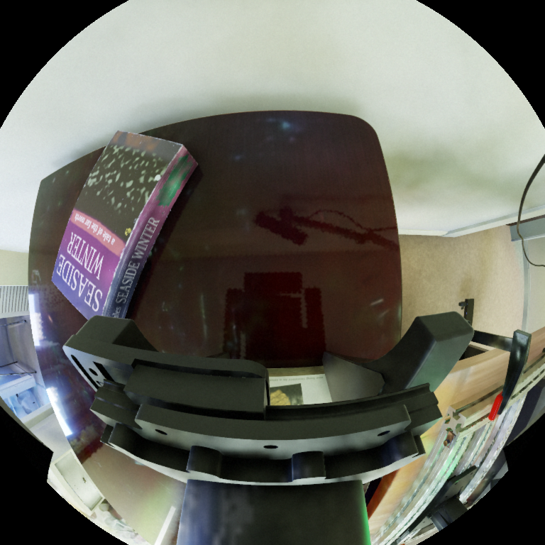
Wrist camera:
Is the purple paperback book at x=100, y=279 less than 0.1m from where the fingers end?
no
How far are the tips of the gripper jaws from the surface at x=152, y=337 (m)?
0.110
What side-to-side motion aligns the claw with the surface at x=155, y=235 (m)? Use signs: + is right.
-0.103
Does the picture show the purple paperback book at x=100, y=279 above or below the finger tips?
above
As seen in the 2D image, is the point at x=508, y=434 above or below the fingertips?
below
